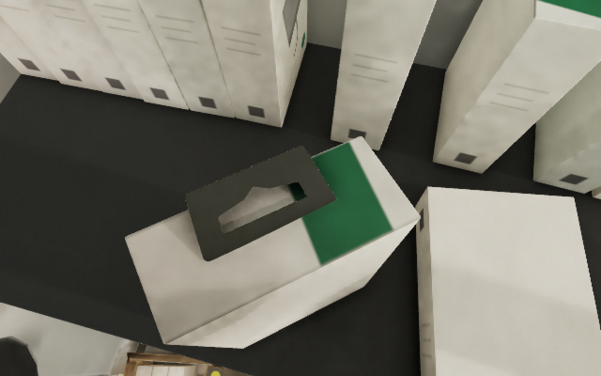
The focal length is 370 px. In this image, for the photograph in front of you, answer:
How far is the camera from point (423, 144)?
0.330m

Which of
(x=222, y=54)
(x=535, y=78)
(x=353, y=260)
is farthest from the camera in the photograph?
(x=222, y=54)

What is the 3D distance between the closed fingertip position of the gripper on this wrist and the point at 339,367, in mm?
178

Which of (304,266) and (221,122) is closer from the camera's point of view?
(304,266)

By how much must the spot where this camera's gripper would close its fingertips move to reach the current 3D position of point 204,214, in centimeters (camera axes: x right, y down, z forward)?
(-4.0, -3.4, 2.8)

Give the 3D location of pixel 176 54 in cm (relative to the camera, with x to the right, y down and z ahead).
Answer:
(-9.3, -9.9, 27.5)

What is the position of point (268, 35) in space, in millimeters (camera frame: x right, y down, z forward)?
(-21, -97, 236)

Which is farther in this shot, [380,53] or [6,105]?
[6,105]

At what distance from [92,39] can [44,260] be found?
0.577 ft

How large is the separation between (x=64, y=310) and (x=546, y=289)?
13.19 inches

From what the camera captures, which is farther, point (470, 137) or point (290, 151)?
point (470, 137)

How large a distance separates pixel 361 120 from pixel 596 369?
0.217 metres

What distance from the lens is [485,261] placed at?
0.241 meters

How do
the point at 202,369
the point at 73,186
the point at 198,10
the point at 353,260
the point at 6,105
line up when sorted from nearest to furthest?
1. the point at 353,260
2. the point at 198,10
3. the point at 73,186
4. the point at 6,105
5. the point at 202,369

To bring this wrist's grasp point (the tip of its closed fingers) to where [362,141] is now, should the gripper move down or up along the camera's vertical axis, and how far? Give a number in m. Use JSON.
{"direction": "up", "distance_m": 0.062}

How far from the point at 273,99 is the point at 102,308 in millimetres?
206

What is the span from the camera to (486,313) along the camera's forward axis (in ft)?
0.752

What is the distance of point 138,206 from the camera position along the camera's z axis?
12.09 inches

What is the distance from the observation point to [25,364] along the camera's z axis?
64mm

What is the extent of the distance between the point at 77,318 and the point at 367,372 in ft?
0.704

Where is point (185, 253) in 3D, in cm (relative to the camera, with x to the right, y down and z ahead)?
(-4.1, 2.3, 13.3)

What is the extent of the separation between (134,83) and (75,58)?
5.0 centimetres

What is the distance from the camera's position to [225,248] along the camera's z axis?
13.2cm

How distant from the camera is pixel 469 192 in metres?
0.259

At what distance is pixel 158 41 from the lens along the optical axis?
266 millimetres

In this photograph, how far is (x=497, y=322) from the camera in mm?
227

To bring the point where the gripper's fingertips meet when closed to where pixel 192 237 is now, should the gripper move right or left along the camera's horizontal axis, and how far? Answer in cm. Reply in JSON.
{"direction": "left", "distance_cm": 4.6}
